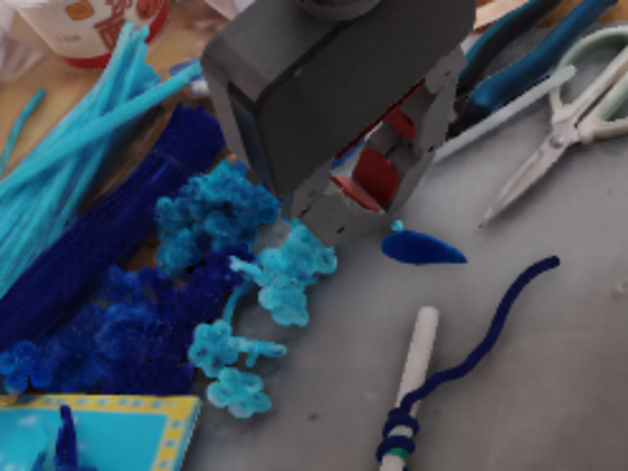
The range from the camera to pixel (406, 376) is 80.5cm.
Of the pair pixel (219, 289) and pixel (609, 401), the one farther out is pixel (219, 289).
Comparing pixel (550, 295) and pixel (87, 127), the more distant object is pixel (87, 127).
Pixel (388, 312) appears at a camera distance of 85.9cm.
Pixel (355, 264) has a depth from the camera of 89.3cm.
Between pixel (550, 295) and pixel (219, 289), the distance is 21.2cm.
